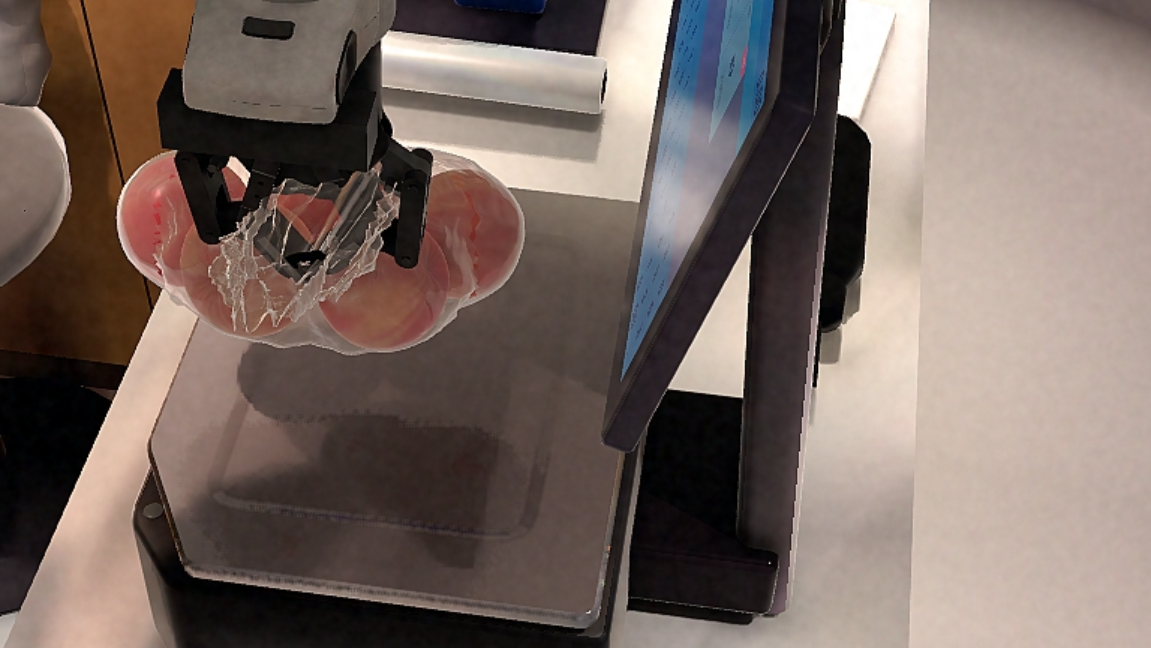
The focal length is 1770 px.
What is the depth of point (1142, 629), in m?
2.15
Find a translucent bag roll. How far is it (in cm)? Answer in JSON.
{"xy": [456, 101], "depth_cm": 156.5}
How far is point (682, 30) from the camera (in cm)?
104.7
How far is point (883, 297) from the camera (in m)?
1.41
